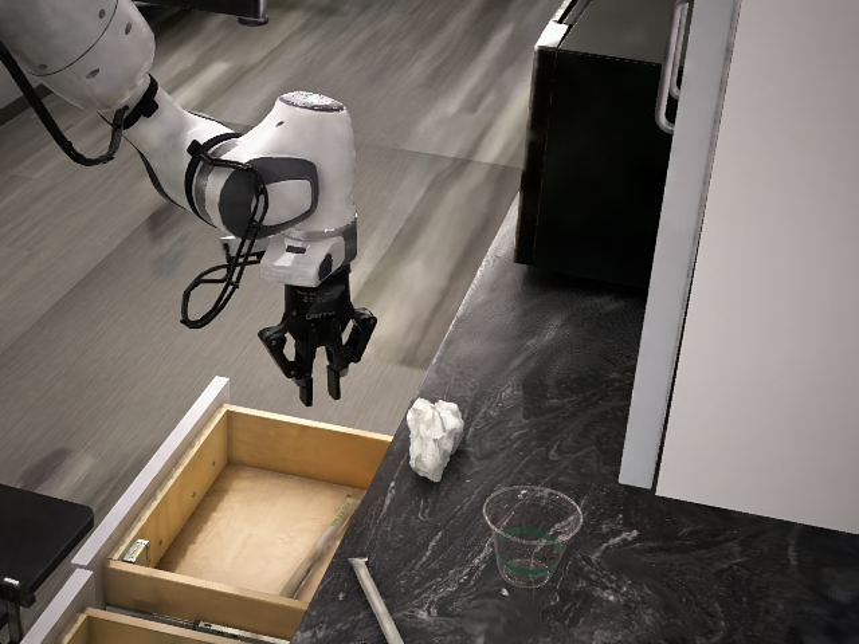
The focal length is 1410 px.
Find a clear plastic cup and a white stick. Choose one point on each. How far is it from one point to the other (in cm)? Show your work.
Clear plastic cup: pixel (540, 530), depth ≈ 144.2 cm
White stick: pixel (368, 586), depth ≈ 137.6 cm
Gap across the image ≈ 17.9 cm
Depth gap = 144.2 - 137.6 = 6.6 cm
Distance = √(gap across the image² + depth gap²) = √(17.9² + 6.6²) = 19.1 cm
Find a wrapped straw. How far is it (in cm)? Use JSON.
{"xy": [345, 510], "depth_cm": 174.0}
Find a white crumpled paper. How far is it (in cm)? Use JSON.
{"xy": [428, 421], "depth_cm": 158.7}
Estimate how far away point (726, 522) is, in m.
1.53
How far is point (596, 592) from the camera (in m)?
1.41
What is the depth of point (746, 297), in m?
0.71
